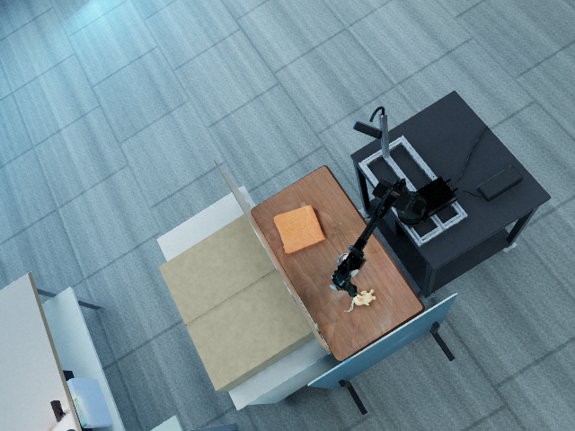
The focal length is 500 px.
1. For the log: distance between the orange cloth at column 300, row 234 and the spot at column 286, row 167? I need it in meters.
0.96
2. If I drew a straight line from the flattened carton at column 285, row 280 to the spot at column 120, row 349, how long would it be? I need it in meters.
1.35
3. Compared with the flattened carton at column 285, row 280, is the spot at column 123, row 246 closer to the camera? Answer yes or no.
No.
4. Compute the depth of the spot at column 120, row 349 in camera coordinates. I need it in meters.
2.54
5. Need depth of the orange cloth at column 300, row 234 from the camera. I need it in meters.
1.78
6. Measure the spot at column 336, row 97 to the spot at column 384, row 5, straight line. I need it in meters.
0.65
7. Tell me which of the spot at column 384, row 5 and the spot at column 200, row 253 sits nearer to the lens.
spot at column 200, row 253
